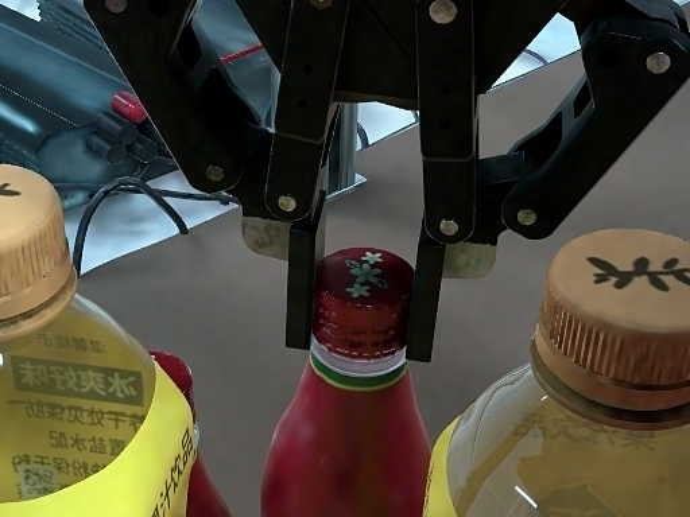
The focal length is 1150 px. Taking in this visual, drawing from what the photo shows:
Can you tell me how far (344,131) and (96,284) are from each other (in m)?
0.18

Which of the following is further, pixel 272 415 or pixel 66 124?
pixel 66 124

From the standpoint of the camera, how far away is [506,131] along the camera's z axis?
0.84 metres

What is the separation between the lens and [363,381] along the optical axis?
0.986 feet

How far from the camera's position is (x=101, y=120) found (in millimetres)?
729

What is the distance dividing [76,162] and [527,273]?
11.63 inches

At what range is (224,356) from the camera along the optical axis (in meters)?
0.62

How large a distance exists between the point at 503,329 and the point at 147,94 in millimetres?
409

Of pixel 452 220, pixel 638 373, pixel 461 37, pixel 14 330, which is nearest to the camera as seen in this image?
pixel 638 373

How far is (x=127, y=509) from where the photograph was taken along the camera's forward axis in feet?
0.67

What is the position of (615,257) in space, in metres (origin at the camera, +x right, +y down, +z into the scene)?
(0.043, 0.000, 0.183)

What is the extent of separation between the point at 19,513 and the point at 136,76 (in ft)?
0.36

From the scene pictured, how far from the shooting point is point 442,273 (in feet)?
0.94

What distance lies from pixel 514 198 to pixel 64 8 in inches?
28.20

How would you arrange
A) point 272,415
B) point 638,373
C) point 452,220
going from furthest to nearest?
point 272,415
point 452,220
point 638,373

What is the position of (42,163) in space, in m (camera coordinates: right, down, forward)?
(-0.190, -0.060, 0.720)

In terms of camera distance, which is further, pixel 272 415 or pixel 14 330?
pixel 272 415

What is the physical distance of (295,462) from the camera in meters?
0.32

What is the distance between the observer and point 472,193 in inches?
10.55

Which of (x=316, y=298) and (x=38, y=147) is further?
(x=38, y=147)

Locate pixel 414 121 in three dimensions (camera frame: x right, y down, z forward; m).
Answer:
(0.052, -0.102, 0.853)

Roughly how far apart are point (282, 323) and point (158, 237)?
12.9 centimetres

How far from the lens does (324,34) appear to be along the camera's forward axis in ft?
0.81
